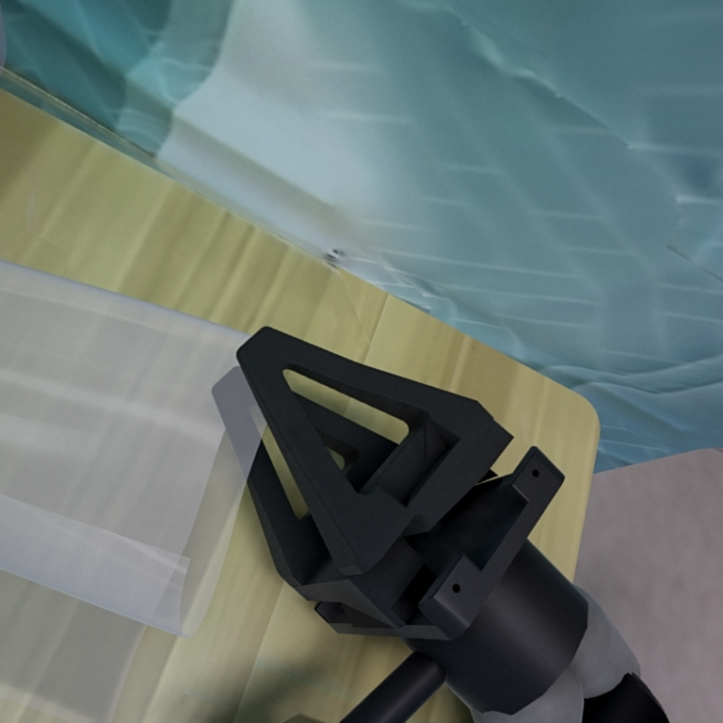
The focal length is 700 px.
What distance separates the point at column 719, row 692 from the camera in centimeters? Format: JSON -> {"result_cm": 129.3}
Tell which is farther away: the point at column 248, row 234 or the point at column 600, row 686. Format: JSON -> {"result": "point at column 248, row 234"}
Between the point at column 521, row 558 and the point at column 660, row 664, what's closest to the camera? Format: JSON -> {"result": "point at column 521, row 558"}
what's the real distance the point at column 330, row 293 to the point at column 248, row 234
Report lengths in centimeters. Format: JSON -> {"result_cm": 4.9}
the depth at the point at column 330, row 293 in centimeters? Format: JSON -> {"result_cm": 34.7}
